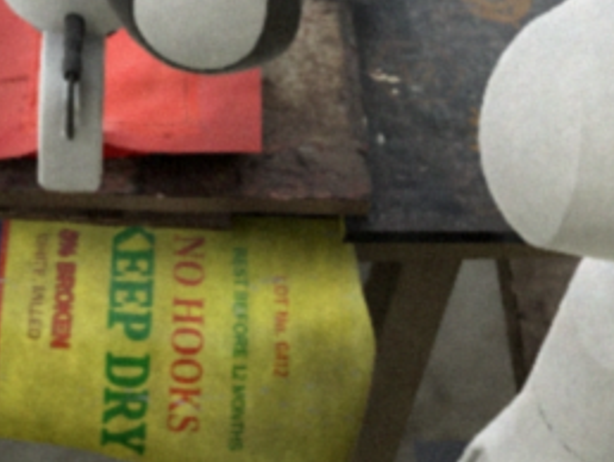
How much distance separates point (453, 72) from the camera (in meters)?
1.160

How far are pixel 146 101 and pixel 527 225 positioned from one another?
0.479m

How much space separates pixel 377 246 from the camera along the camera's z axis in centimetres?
108.9

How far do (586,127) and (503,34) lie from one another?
2.014 feet

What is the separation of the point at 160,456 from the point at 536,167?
45.4 centimetres

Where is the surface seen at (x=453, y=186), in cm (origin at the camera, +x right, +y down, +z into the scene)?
(10.1, -3.0, 108.2)

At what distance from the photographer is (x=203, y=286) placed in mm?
1016

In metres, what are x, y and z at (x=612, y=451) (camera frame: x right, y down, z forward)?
(0.149, 0.107, 0.754)

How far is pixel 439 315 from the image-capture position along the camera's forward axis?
47.58 inches

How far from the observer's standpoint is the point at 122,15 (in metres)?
0.777

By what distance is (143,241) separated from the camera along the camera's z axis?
1.032 meters

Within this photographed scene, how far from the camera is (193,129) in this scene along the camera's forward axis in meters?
1.036

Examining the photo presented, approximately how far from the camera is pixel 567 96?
0.598 meters

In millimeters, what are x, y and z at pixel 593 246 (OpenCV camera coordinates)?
(115, 6, 625)

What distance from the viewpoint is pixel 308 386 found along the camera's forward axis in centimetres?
99.6
